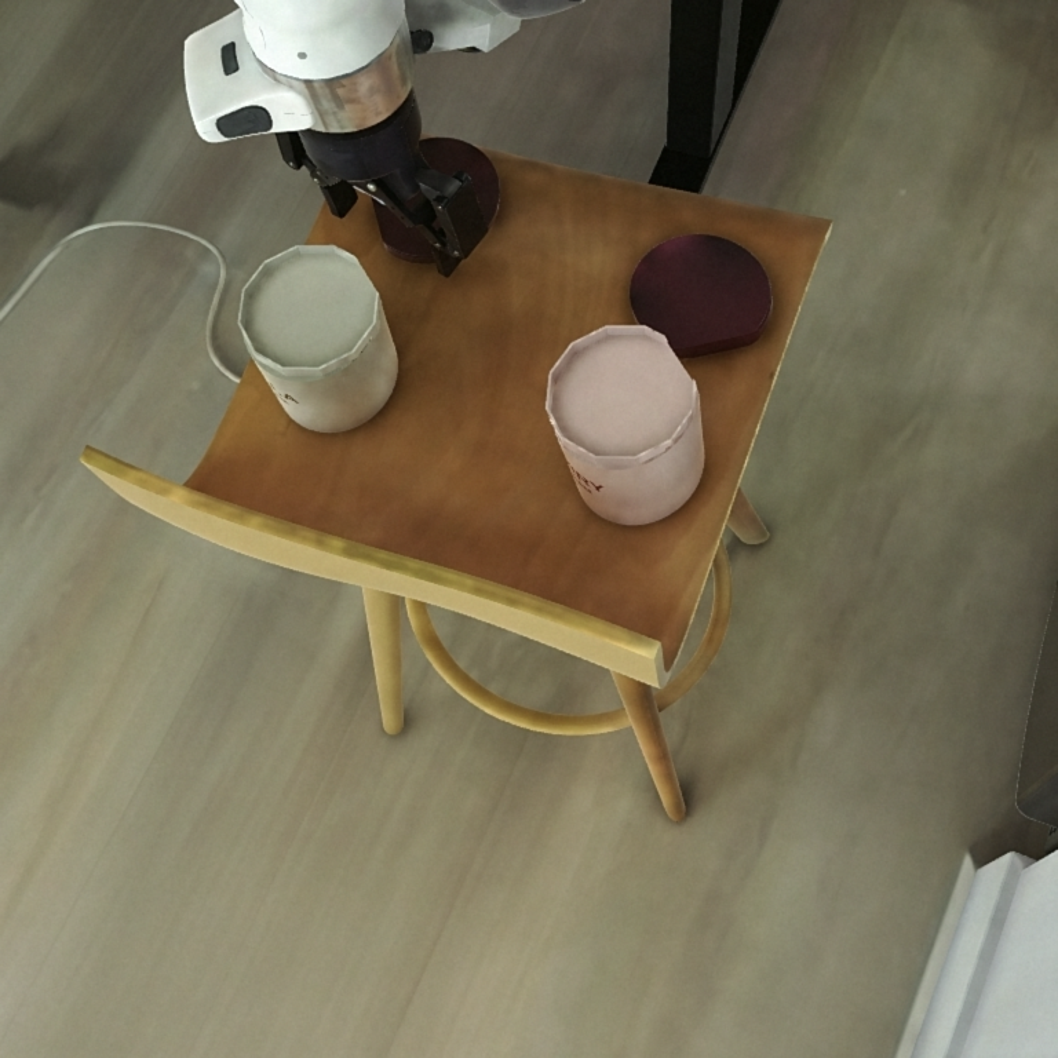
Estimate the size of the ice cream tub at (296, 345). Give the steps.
True span ≈ 12.0 cm
Opposite edges: (274, 257), (370, 417)
Apparent span = √((370 − 274)² + (417 − 257)²) = 187 px
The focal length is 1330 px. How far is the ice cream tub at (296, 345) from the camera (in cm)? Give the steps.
Depth = focal length × true span ÷ apparent span = 1330 × 12.0 ÷ 187 = 85.3 cm
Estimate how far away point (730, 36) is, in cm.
139.8
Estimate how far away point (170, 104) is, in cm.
178.2
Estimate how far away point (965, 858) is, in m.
1.316
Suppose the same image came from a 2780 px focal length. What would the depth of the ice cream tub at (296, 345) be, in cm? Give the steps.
Depth = focal length × true span ÷ apparent span = 2780 × 12.0 ÷ 187 = 178.4 cm
